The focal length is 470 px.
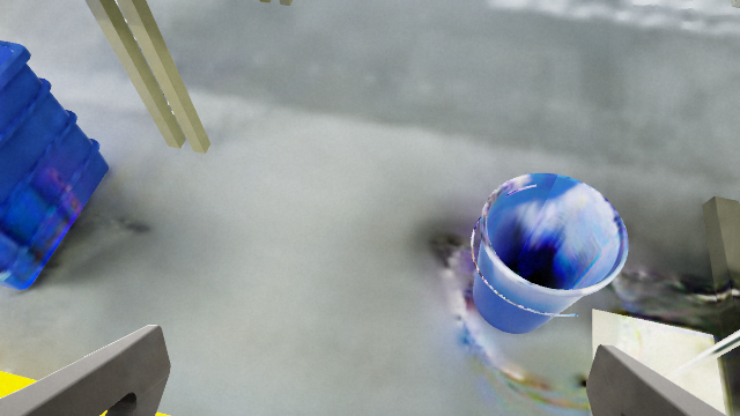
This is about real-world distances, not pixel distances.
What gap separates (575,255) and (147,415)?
1001mm

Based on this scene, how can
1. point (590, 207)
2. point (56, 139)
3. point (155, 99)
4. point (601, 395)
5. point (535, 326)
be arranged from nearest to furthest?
point (601, 395), point (590, 207), point (535, 326), point (56, 139), point (155, 99)

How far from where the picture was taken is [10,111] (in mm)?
1000

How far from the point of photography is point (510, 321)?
0.974m

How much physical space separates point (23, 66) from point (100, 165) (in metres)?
0.327

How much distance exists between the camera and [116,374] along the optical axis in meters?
0.090

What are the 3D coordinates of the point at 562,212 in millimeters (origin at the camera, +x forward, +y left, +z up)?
(954, -393, -8)

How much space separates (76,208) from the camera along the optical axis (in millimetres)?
1223

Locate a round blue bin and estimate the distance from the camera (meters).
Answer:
(530,244), 1.069 meters

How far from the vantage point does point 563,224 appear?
97.3cm

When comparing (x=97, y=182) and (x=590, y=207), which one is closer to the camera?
(x=590, y=207)

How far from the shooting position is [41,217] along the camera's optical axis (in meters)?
1.117

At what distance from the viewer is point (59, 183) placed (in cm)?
115.4

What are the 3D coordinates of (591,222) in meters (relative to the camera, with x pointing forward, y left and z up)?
(0.910, -0.431, -0.028)

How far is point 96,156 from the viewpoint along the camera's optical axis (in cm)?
125.9

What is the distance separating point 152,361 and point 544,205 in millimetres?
950

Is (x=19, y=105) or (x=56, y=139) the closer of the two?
(x=19, y=105)
